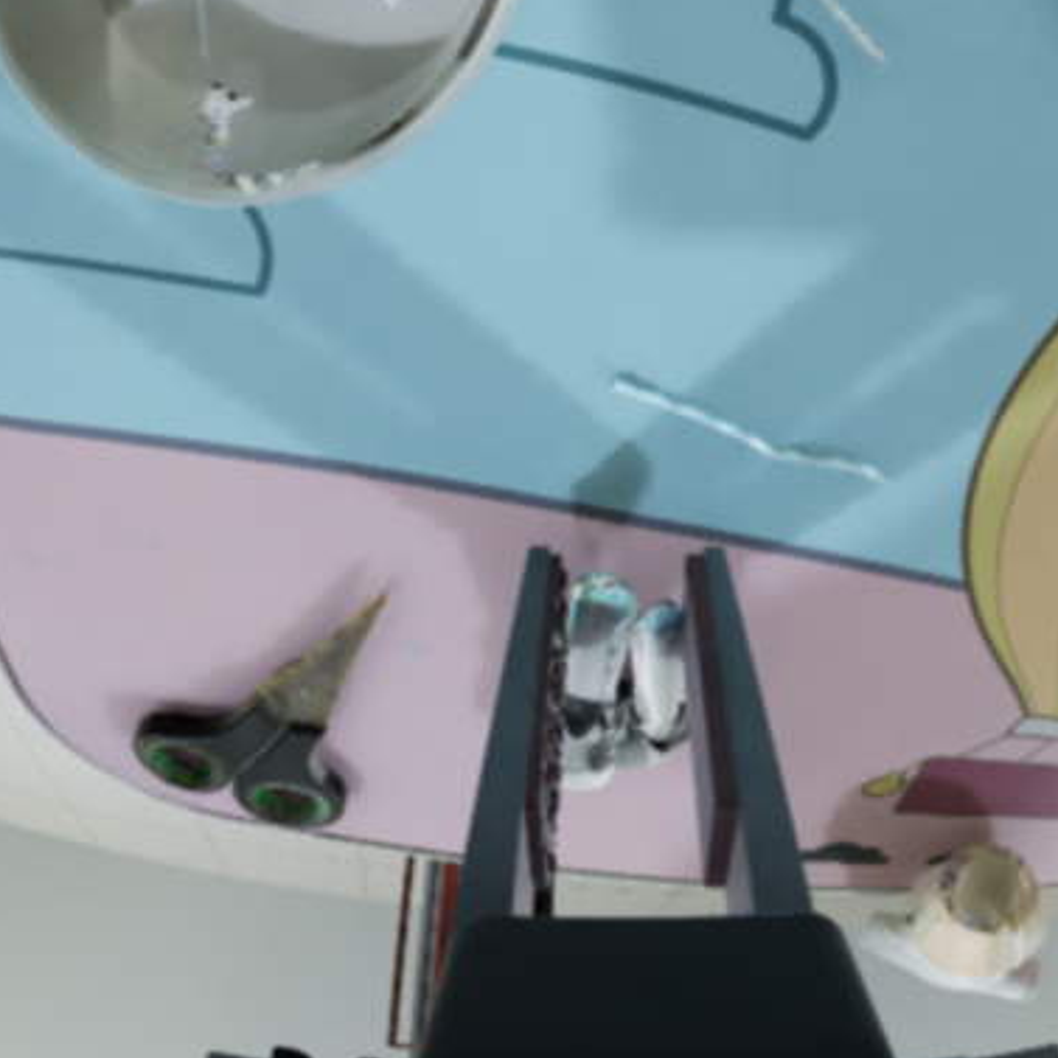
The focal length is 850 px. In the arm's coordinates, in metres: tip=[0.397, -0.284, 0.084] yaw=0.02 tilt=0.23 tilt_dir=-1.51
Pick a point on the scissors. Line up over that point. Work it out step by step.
Scissors: at (293, 728)
Where the gripper would land: (625, 542)
Offset right in the image ≈ -0.080 m
Offset up in the image ≈ -0.056 m
Image right, in the arm's axes = (cos(yaw), sin(yaw)) = (cos(0.02), sin(0.02)) = (1.000, 0.020)
Image up, in the arm's axes = (-sin(yaw), cos(yaw)) = (-0.020, 1.000)
Move = offset right × image right + offset up × image up = -0.080 × (1.000, 0.020) + (-0.056) × (-0.020, 1.000) = (-0.079, -0.058) m
Target = tip + move = (0.397, -0.284) + (-0.079, -0.058) = (0.318, -0.342) m
Distance to move = √((-0.079)² + (-0.058)²) = 0.098 m
Lined up already (within 0.02 m)? 0.098 ≥ 0.02, so no
